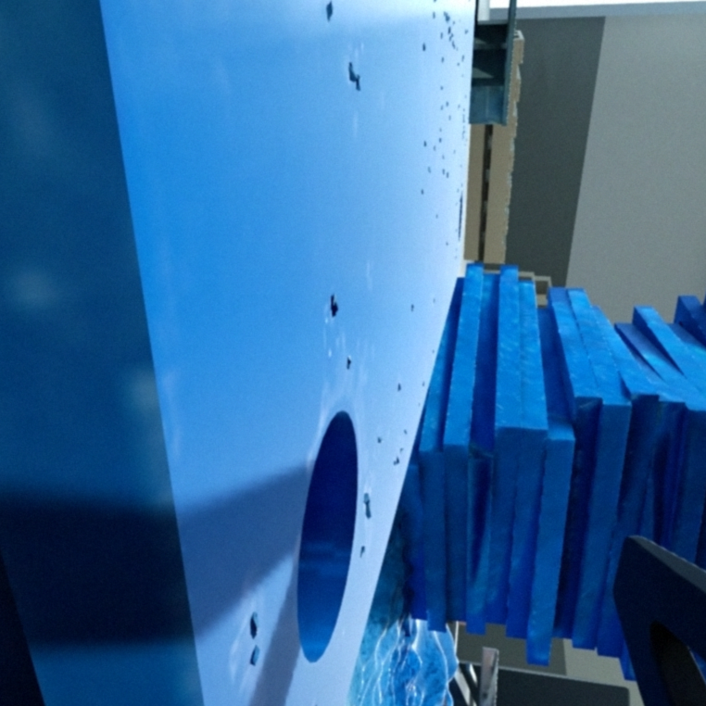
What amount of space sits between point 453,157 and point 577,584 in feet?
2.312

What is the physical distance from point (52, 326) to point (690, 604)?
90 mm

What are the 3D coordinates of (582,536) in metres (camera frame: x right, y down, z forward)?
(0.307, 0.246, 0.798)

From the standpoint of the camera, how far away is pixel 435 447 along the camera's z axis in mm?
768

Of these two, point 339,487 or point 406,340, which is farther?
point 406,340

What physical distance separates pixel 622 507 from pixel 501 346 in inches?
10.71

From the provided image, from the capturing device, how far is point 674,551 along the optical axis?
73.1 centimetres

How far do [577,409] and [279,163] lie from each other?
735 mm

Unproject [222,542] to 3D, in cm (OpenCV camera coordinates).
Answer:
(-1.1, 1.7, 5.3)

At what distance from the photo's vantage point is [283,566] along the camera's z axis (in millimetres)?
71

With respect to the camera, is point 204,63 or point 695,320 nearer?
point 204,63

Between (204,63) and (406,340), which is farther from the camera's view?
(406,340)

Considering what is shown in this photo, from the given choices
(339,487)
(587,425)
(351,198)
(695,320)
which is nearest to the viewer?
(351,198)

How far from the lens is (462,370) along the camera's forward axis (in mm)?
872

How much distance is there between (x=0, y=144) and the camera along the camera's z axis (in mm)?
33

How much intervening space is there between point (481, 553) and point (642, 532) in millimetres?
217

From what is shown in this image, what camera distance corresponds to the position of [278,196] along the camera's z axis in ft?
0.206

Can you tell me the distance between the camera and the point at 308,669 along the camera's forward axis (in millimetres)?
86

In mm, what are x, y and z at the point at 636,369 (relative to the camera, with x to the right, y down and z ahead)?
(372, 22, 792)

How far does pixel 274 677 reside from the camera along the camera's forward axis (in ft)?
0.231

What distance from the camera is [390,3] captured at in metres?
0.118

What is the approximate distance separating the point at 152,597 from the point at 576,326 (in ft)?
3.247

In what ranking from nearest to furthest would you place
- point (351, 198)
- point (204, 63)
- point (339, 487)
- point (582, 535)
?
point (204, 63), point (351, 198), point (339, 487), point (582, 535)
